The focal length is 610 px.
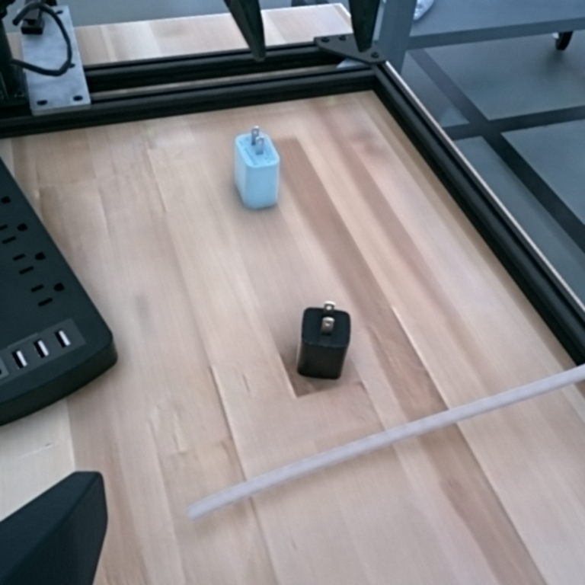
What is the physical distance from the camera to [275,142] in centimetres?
56.4

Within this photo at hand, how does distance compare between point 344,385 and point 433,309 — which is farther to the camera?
point 433,309

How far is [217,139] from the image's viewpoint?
1.843 feet

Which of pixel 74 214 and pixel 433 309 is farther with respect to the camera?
pixel 74 214

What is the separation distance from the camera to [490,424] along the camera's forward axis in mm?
392

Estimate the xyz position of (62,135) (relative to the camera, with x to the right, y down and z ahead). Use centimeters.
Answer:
(-20.6, -14.1, 54.9)

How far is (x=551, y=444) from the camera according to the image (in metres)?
0.39

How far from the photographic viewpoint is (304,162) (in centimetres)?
54.9

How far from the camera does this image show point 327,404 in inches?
15.47

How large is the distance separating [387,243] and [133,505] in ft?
0.90

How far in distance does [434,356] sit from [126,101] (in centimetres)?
35.5

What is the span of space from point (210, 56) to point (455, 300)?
357 millimetres

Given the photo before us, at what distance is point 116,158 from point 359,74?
25.7 cm

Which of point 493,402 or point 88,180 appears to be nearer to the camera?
point 493,402

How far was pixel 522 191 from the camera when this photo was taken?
1746 millimetres

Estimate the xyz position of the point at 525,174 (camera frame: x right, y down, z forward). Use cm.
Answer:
(68.5, -34.5, 179.6)

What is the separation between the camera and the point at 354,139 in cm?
57.6
